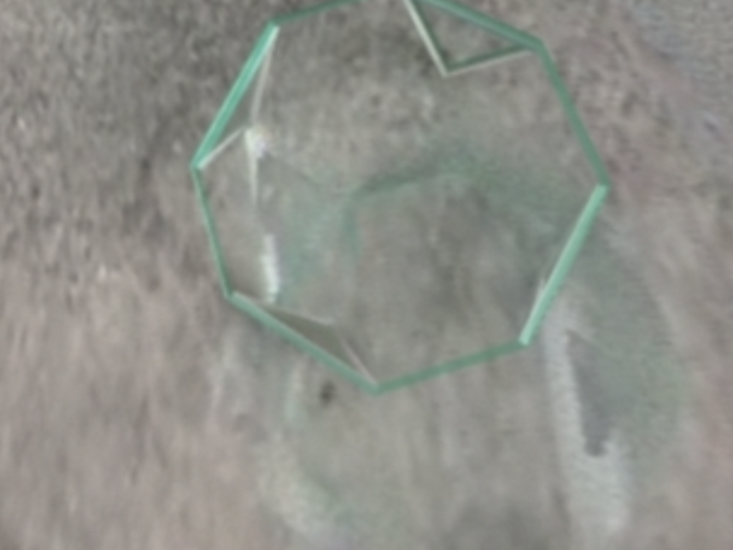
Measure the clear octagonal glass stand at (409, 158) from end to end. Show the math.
Actual size ~ 15.1 cm
Edge pixels: (308, 353), (485, 14)
Size in the image = sqrt((485 - 308)**2 + (353 - 14)**2) = 382 px
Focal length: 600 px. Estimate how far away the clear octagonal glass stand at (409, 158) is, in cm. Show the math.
Depth = focal length * actual size / size in the image = 600 * 15.1 / 382 = 23.7 cm
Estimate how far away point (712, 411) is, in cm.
22.8
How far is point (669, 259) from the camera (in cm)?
24.3
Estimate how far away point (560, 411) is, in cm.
23.7
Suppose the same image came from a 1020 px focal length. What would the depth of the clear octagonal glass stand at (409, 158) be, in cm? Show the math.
Depth = focal length * actual size / size in the image = 1020 * 15.1 / 382 = 40.3 cm
